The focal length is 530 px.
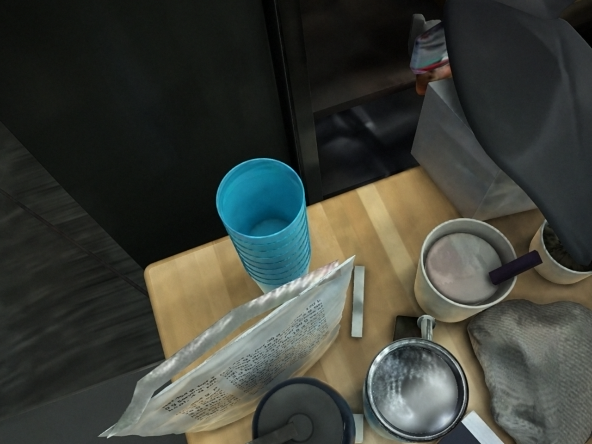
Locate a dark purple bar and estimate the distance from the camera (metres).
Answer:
[502,276], 0.551 metres

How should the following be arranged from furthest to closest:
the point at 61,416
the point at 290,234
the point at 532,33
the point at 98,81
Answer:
the point at 61,416, the point at 98,81, the point at 532,33, the point at 290,234

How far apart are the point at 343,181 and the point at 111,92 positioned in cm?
79.3

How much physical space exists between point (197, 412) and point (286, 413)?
10.1 centimetres

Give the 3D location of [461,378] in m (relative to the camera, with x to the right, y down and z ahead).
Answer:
(0.142, 0.134, 0.456)

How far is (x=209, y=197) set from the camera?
1.080 m

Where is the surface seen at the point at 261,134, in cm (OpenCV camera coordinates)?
(-6.6, -16.8, 102.4)

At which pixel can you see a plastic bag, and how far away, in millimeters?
[185,406], 432 millimeters

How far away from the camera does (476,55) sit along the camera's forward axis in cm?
56.7

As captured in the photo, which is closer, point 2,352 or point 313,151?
point 313,151

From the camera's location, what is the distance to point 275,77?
91.5 cm

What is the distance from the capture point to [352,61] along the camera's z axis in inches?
43.67

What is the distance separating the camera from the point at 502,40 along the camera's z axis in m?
0.572

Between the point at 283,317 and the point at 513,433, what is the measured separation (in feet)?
1.086

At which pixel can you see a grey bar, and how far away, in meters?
(357, 309), 0.659 meters

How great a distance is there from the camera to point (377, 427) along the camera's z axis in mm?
490

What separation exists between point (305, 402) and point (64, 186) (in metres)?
0.555

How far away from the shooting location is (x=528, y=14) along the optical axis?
589 millimetres

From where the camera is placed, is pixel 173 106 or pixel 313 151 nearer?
pixel 173 106

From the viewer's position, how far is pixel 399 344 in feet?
1.544

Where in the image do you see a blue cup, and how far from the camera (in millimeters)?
(262, 217), 567 millimeters
